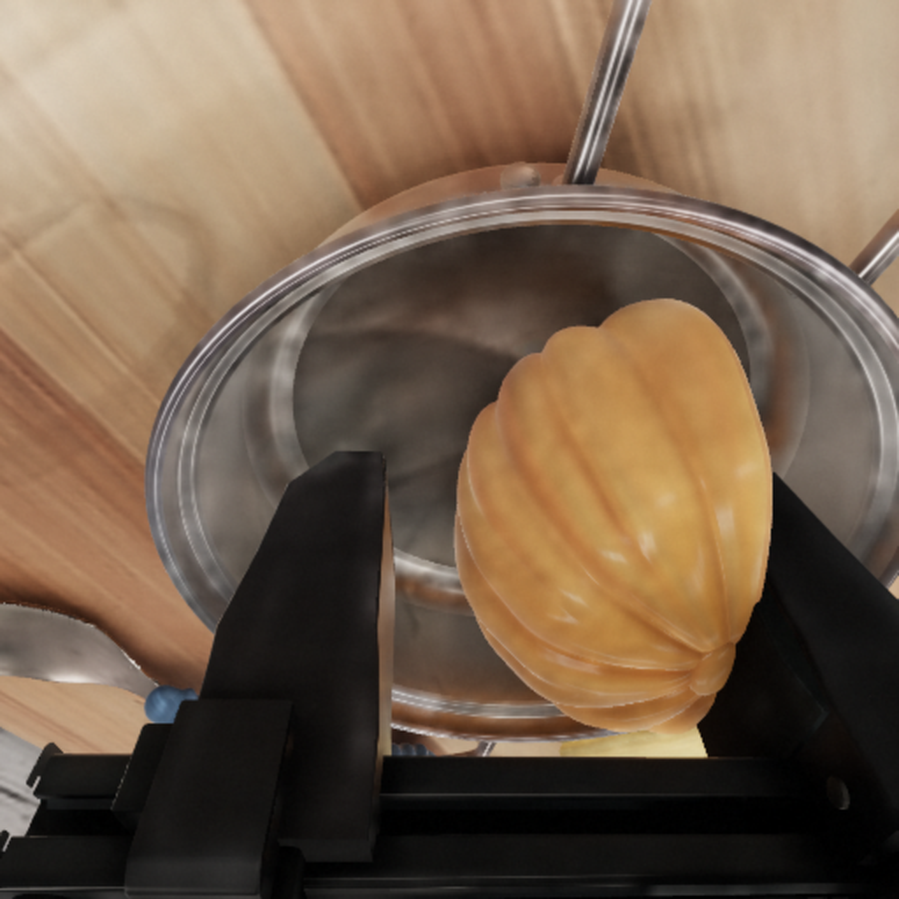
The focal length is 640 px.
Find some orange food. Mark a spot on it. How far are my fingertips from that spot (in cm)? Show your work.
Where the fingertips would meet: pixel (529, 505), depth ≈ 9.2 cm
Orange food: pixel (629, 415), depth ≈ 6.6 cm
Forward = object depth − fingertip depth = 6.6 − 9.2 = -2.6 cm
Right of the fingertips ≈ 0.7 cm
Down from the fingertips ≈ -1.1 cm
Straight-line distance = √(forward² + right² + down²) = √((-2.6)² + 0.7² + (-1.1)²) = 2.9 cm
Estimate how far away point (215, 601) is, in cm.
9.5
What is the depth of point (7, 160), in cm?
8.3
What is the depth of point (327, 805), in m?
0.053
